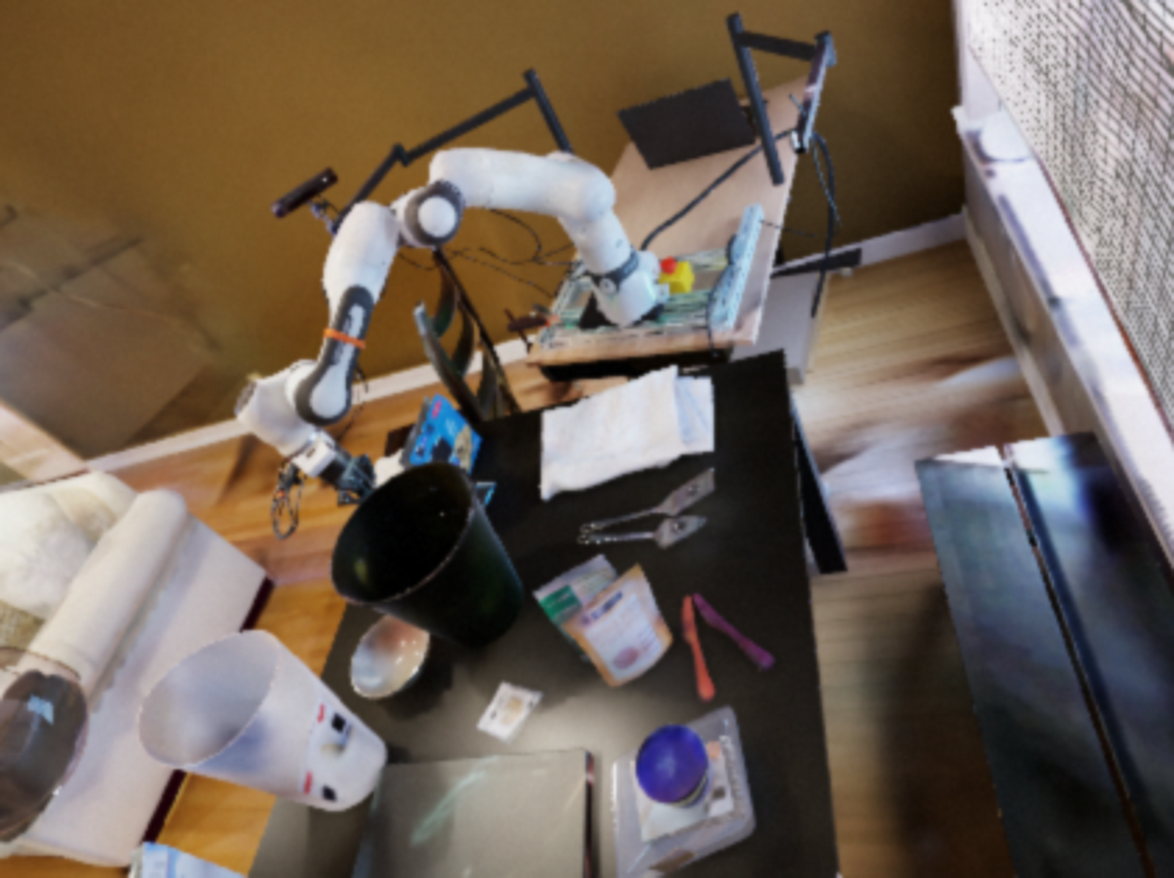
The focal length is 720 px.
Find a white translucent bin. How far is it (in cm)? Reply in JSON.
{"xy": [288, 714], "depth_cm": 101.8}
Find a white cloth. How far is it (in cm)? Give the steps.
Location: (651, 433)
Opposite edges: (541, 453), (711, 403)
Apparent size = √((711 - 541)² + (453 - 403)²) = 177 px
True size ≈ 37.4 cm
Distance from the camera = focal length · true size / apparent size = 720 · 37.4 / 177 = 152.1 cm
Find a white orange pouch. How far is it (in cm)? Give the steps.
Location: (609, 620)
Opposite edges: (591, 657), (654, 606)
Apparent size = √((654 - 591)² + (657 - 606)²) = 81 px
True size ≈ 12.1 cm
Distance from the camera = focal length · true size / apparent size = 720 · 12.1 / 81 = 107.6 cm
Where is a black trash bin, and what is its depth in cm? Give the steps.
Location: (400, 558)
Opposite edges: (351, 513), (518, 579)
Apparent size = √((518 - 351)² + (579 - 513)²) = 180 px
True size ≈ 31.7 cm
Distance from the camera = focal length · true size / apparent size = 720 · 31.7 / 180 = 126.8 cm
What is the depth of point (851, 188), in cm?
245.9
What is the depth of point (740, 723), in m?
1.015
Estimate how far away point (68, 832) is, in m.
2.059
